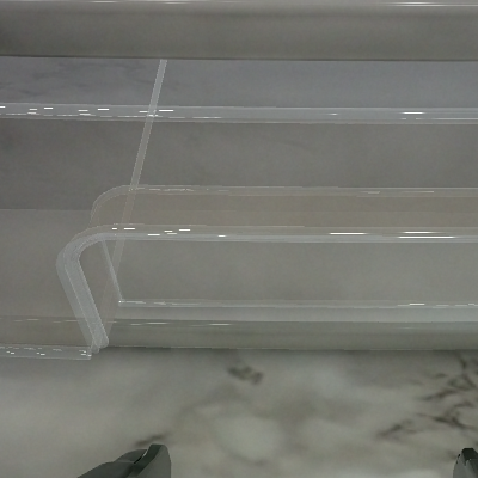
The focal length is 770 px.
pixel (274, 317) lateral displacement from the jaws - Left: 0.3 inches
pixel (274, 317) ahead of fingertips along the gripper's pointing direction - 1.6 inches
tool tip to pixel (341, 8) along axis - 0.9 inches
